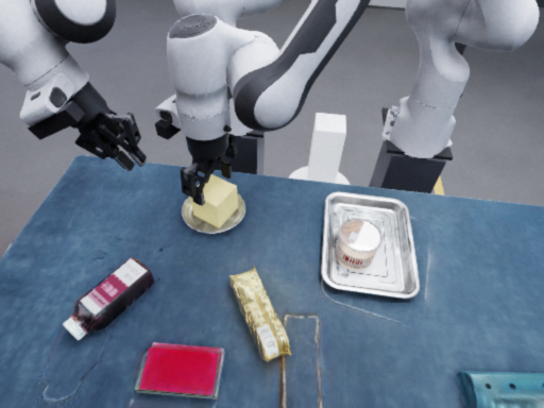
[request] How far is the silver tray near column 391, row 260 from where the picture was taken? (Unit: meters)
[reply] 0.749 m.
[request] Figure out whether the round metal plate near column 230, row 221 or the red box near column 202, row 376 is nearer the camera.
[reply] The red box.
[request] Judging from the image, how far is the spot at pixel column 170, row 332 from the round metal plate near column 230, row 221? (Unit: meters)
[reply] 0.260 m.
